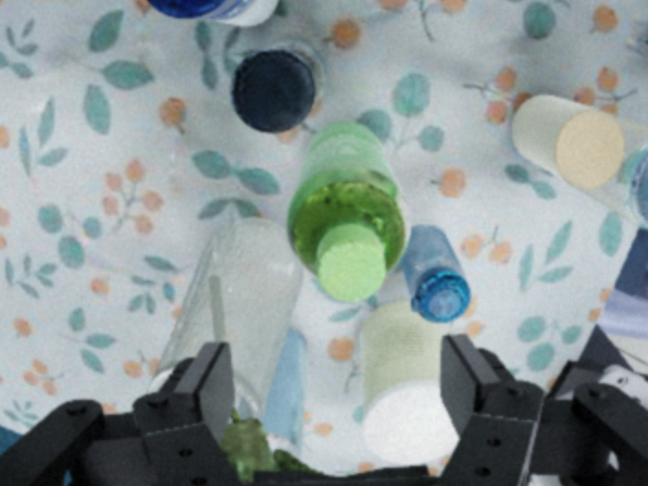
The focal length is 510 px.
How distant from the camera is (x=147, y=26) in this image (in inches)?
14.32

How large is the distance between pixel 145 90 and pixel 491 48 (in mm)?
279

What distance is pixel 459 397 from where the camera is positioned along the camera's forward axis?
127mm

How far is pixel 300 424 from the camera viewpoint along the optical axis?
360 mm

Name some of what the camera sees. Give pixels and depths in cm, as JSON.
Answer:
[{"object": "green bottle", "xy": [346, 154], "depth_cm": 26.8}, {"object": "clear beige container", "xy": [597, 167], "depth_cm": 25.2}]

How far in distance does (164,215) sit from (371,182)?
249mm

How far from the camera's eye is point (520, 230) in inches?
16.59

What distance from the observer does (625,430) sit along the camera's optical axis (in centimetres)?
8.2

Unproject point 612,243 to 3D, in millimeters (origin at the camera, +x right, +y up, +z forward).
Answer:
(270, -2, 424)

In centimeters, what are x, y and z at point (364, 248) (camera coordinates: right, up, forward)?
(1.6, -0.2, 20.3)

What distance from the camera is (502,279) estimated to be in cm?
44.0

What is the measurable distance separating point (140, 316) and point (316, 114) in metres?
0.255

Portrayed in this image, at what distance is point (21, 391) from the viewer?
0.517 meters

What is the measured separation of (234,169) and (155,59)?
112 millimetres

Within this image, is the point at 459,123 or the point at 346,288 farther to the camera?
the point at 459,123

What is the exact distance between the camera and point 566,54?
1.185ft

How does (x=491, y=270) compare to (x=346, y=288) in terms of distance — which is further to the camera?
(x=491, y=270)
